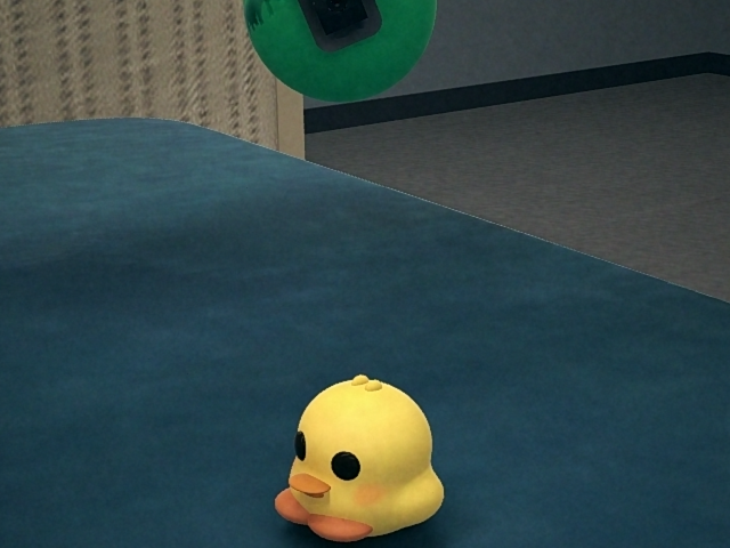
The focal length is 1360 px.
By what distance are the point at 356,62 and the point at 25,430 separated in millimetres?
159

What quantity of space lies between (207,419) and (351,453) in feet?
0.280

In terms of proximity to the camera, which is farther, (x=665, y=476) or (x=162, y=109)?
(x=162, y=109)

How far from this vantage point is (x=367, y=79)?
1.437 feet

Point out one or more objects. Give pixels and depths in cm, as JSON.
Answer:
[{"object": "yellow duck", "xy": [384, 442], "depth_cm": 27.7}]

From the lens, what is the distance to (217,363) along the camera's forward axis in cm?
39.1

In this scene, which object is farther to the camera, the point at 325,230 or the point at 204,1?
the point at 204,1

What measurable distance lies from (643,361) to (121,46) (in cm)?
95.5

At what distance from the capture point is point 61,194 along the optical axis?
0.585m

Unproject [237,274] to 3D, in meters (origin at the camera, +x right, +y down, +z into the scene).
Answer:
(-0.044, 0.000, 0.472)

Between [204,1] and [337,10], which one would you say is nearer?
[337,10]

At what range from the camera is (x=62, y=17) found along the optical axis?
121.5 cm

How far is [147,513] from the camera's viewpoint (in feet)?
0.998

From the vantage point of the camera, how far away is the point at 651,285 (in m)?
0.451

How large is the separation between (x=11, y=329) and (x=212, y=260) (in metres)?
0.088

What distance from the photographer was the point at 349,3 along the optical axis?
16.25 inches

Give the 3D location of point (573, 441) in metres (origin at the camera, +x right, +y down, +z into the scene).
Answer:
(0.051, 0.041, 0.336)

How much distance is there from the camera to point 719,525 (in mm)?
294
